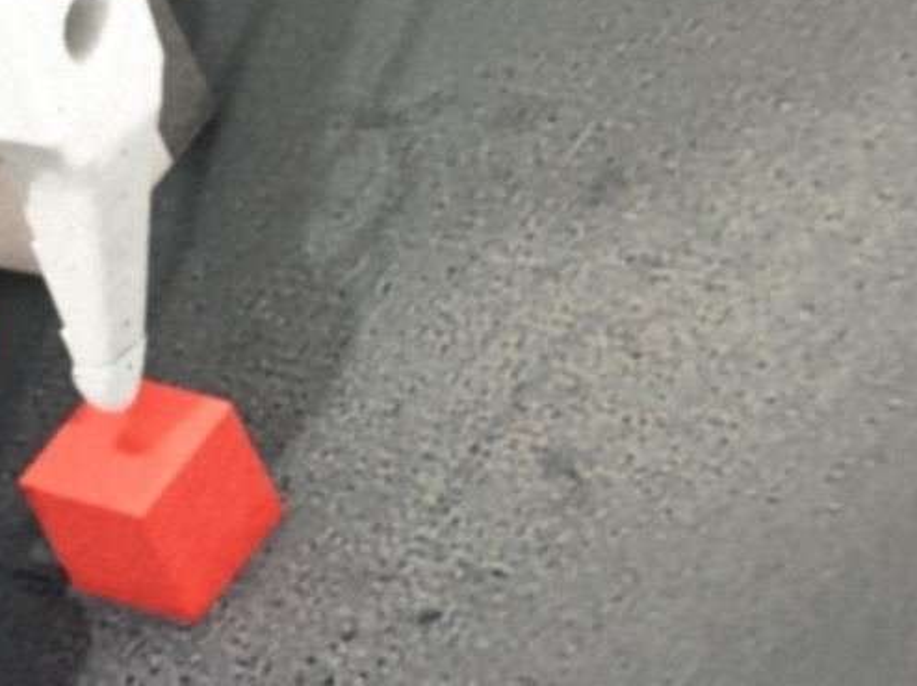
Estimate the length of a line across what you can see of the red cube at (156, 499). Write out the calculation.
True size ≈ 4.1 cm
Endpoints: (65, 427), (241, 566)
Size in pixels = sqrt((241 - 65)^2 + (566 - 427)^2) = 224 px
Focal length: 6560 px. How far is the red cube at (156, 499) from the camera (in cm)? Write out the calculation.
Distance = focal length * true size / size in pixels = 6560 * 4.1 / 224 = 120.1 cm
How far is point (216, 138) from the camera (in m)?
1.31
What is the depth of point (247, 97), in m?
1.32
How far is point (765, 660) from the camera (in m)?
1.15
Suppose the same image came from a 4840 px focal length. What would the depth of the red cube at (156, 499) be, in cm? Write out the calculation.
Distance = focal length * true size / size in pixels = 4840 * 4.1 / 224 = 88.6 cm
